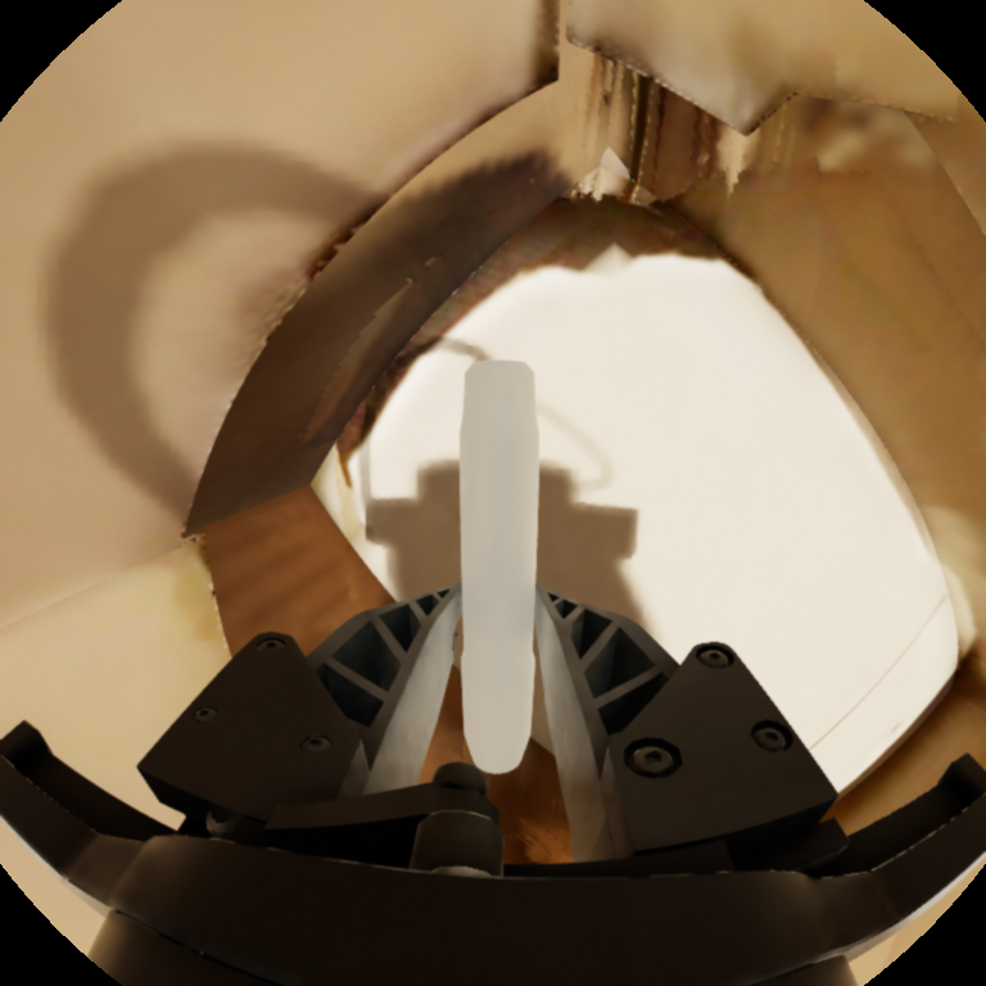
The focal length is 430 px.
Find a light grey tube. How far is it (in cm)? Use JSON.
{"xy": [512, 520], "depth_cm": 9.3}
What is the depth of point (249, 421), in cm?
14.3
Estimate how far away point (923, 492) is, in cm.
17.3
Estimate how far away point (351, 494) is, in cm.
24.4
